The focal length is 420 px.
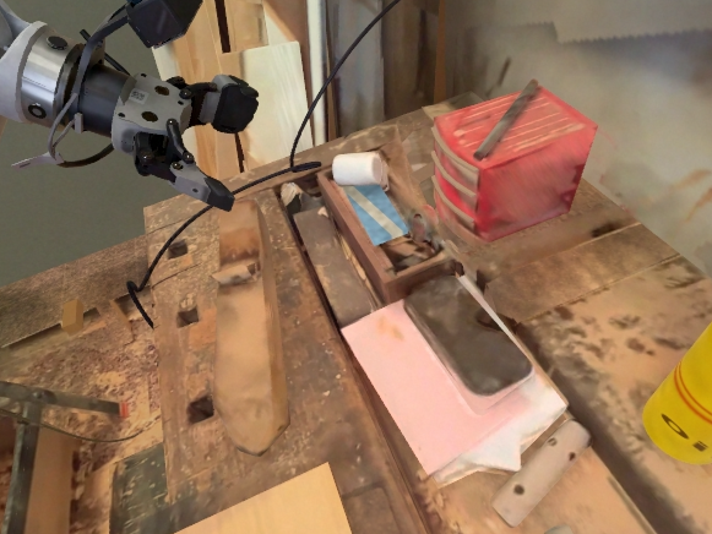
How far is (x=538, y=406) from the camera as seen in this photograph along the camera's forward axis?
477 millimetres

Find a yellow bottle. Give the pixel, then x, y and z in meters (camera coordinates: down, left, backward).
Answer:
(688, 418), at (0.123, -0.270, -0.349)

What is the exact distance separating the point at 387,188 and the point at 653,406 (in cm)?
48.1

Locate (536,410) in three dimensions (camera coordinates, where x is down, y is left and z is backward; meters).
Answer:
(0.159, -0.200, -0.474)

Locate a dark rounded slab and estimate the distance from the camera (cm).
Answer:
(449,323), 53.4 cm

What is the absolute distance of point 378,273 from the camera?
584mm

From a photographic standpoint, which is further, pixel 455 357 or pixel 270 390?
pixel 455 357

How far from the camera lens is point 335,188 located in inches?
29.51

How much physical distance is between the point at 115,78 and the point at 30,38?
2.29 inches

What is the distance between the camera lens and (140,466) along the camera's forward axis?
478mm

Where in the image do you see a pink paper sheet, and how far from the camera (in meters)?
[379,343], 0.539 meters

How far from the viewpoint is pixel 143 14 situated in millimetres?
289

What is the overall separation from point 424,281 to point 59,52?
453mm

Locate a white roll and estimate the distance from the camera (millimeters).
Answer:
(354, 167), 675 millimeters

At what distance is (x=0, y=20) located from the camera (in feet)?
1.097

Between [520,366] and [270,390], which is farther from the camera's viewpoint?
[520,366]

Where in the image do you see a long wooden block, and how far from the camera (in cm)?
[253,354], 47.6 cm

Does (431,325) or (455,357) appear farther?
(431,325)

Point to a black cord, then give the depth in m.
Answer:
(295, 170), 0.747 m

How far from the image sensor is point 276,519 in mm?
396

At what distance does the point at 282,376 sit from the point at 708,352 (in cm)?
39.1

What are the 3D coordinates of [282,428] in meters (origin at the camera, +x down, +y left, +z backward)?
(0.173, 0.079, -0.457)

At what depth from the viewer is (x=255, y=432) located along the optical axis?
17.04 inches
